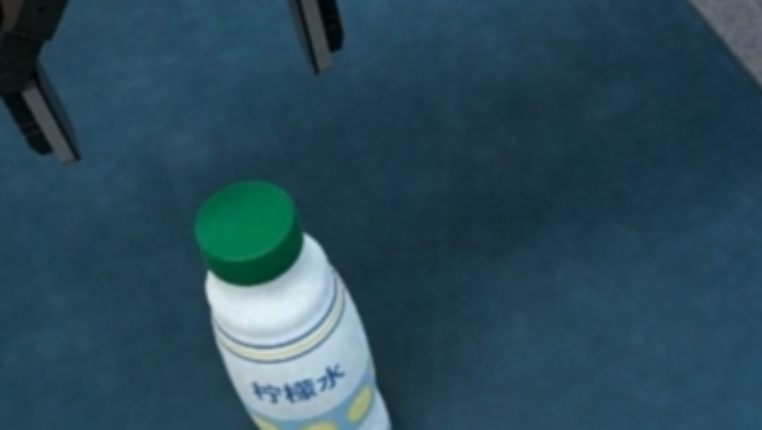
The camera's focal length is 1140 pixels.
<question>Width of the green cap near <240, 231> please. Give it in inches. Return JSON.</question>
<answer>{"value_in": 1.6}</answer>
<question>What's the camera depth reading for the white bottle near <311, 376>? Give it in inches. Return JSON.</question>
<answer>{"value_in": 19.6}</answer>
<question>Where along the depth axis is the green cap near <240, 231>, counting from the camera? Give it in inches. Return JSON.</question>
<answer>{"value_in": 17.6}</answer>
